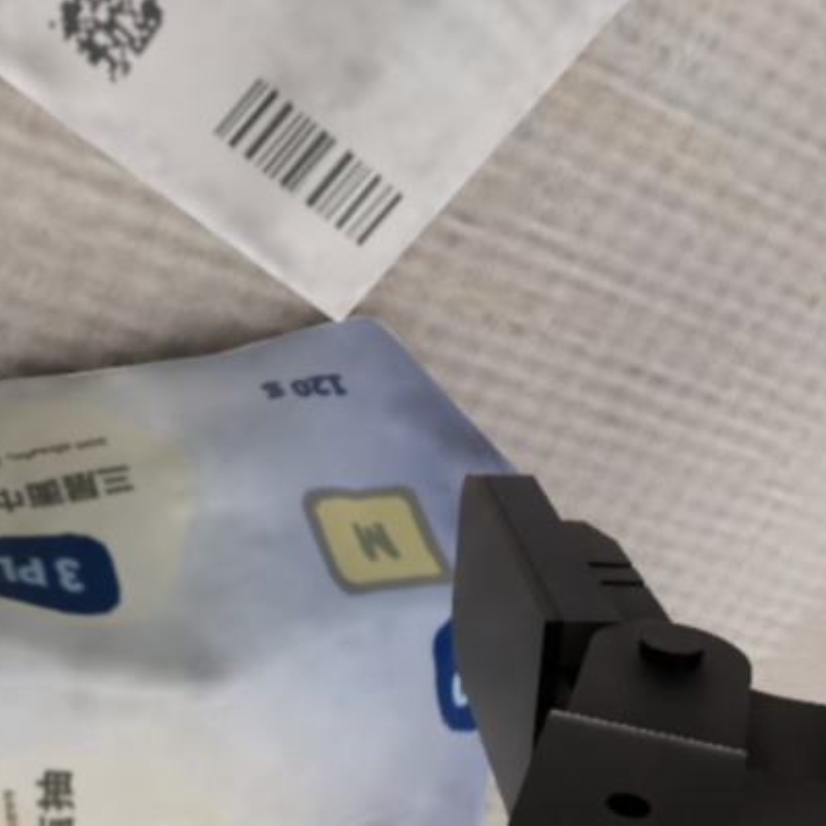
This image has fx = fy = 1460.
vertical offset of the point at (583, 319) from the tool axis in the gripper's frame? down 0.037 metres
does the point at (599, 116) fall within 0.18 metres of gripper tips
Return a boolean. false
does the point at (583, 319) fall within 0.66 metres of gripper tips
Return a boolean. true
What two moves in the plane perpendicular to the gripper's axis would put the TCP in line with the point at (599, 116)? right 0.097 metres / up 0.019 metres
